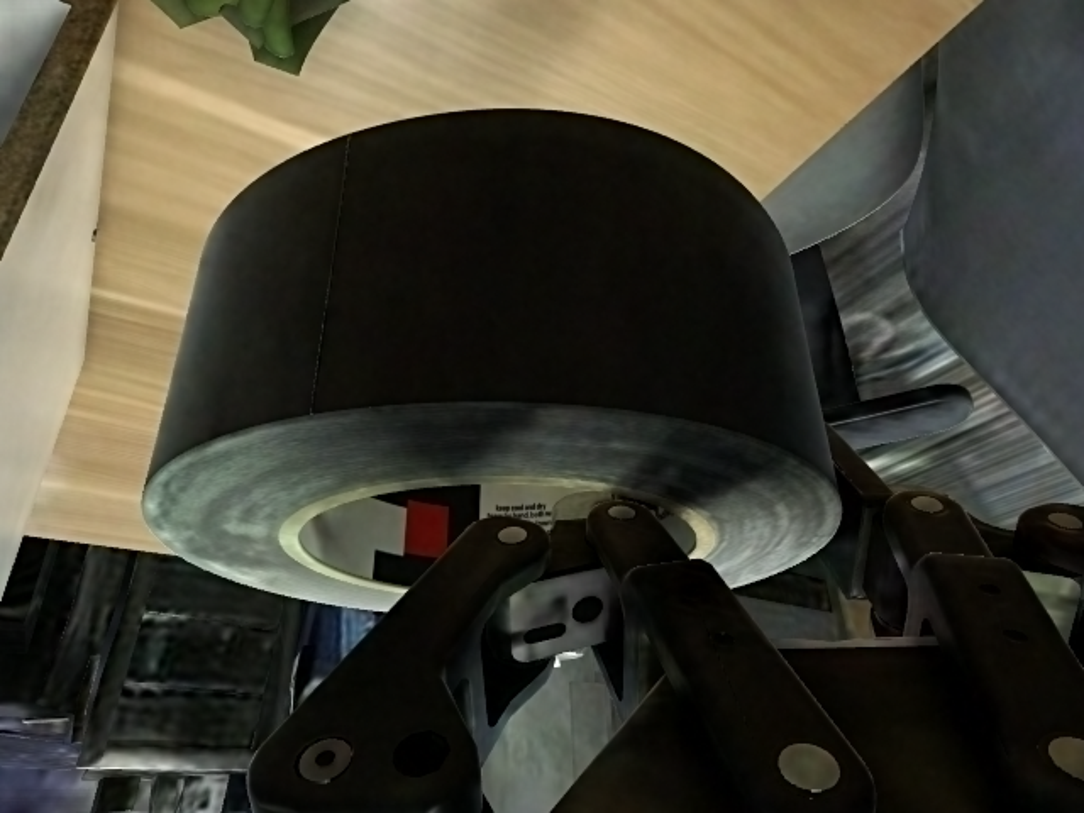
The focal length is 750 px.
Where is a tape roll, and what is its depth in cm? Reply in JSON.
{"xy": [642, 283], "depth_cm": 10.2}
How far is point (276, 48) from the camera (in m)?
0.257
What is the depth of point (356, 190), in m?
0.109
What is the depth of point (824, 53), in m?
0.321
